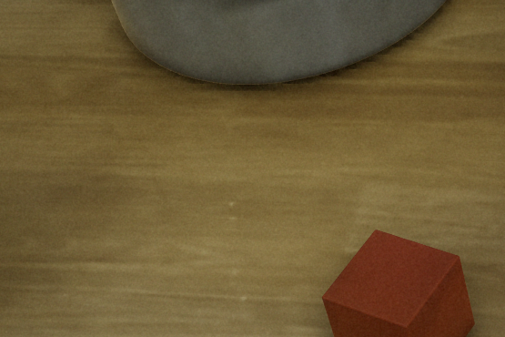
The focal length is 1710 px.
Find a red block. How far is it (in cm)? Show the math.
Position in the image: (423, 285)
Edges: (322, 296), (468, 296)
Size in pixels = 468 - 322 = 146 px
Actual size ≈ 3.8 cm
Distance from the camera = focal length × actual size / size in pixels = 1710 × 3.8 / 146 = 44.5 cm
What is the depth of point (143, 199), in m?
0.504
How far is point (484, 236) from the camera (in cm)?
46.0
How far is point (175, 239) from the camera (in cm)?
48.8
